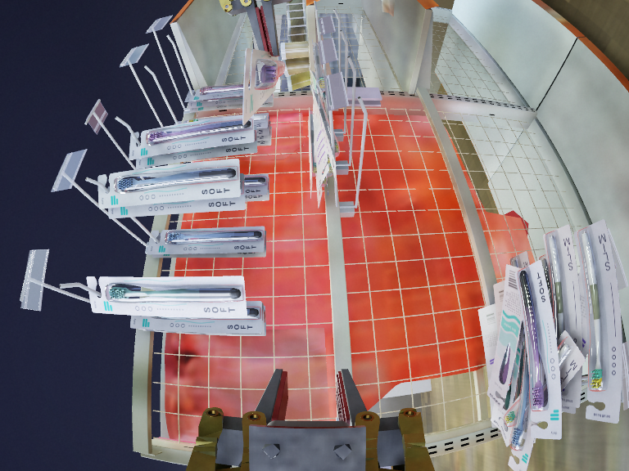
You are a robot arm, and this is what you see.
Depth of point (348,7) from the viewer, in centimetres?
Answer:
126 cm.
What's the distance from my viewpoint to the toothbrush packet @ (205,132), in centimetres?
Answer:
46 cm.
The bar @ (139,381) or the soft pack @ (136,190): which one is nearer the camera?
Answer:
The soft pack.
what's the real distance point (348,7) to the toothbrush packet @ (205,132)
Use centimetres.
Answer:
134 cm.
what is distance between the soft pack @ (136,190) and the bar @ (139,381)
Use centimetres.
Answer:
34 cm.
Say the depth of point (576,376). Use centimetres.
Answer:
24 cm.
